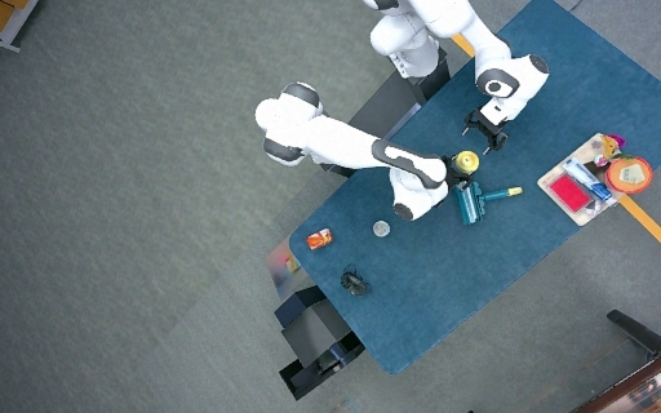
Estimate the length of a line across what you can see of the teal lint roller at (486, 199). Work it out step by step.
Real size: about 22.4 cm
Edge pixels: (458, 206), (521, 191)
Size in pixels = sqrt((521 - 458)^2 + (206 - 191)^2) = 65 px
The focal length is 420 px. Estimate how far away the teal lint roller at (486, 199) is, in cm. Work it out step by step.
Depth = focal length * real size / size in pixels = 420 * 22.4 / 65 = 144.7 cm
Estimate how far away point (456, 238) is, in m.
1.599
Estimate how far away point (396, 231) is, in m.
1.678
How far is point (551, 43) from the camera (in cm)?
151.9
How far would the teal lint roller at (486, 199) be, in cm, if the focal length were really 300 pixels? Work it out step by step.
Depth = focal length * real size / size in pixels = 300 * 22.4 / 65 = 103.4 cm
